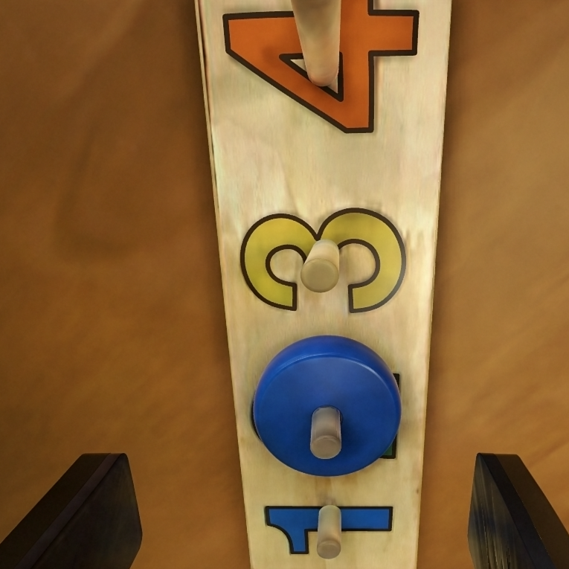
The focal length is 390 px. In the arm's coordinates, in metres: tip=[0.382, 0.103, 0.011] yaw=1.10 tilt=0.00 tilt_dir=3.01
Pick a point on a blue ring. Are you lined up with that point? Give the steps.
Blue ring: pixel (285, 397)
Where the gripper would land: (314, 410)
Offset right in the picture ≈ -0.007 m
Offset up in the picture ≈ 0.003 m
Picture right, in the arm's axes = (cos(yaw), sin(yaw)) = (cos(1.10), sin(1.10)) = (0.454, 0.891)
Picture up, in the arm's axes = (-sin(yaw), cos(yaw)) = (-0.891, 0.454)
Move = offset right × picture right + offset up × picture up = -0.007 × (0.454, 0.891) + 0.003 × (-0.891, 0.454) = (-0.006, -0.005) m
Goal = tip + move = (0.382, 0.103) + (-0.006, -0.005) = (0.376, 0.098) m
Length of the move = √((-0.006)² + (-0.005)²) = 0.008 m
Lined up (within 0.02 m)? 0.008 < 0.02, so yes
